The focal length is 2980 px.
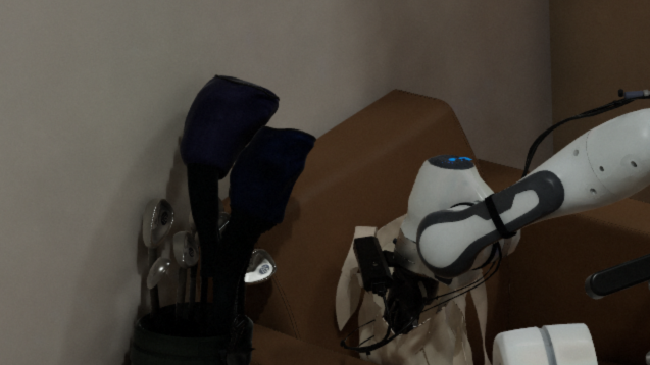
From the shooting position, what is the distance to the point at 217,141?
443.5 centimetres

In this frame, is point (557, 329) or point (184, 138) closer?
point (557, 329)

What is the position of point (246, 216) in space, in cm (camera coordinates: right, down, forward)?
(-11.6, 5.1, 441.5)

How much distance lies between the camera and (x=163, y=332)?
4.525m

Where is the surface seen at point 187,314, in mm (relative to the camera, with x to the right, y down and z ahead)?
(-213, 204, 4597)

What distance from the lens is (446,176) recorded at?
4.414 m

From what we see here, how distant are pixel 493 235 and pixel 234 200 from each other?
1.309 feet

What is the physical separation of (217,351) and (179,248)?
0.543ft

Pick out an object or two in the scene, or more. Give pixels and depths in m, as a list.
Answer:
- golf club head cover [254,169]: 4.409 m
- iron club [154,233]: 4.509 m

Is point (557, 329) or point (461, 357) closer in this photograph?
point (557, 329)

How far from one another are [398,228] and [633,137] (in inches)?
25.64

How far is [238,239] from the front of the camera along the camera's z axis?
443.4 centimetres

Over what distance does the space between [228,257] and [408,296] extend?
11.07 inches

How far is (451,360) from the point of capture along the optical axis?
4.565 metres

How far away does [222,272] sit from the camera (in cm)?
444.8

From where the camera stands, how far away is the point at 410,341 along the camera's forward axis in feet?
14.631

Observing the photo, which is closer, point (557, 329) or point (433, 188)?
point (557, 329)

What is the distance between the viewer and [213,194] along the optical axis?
4447 mm
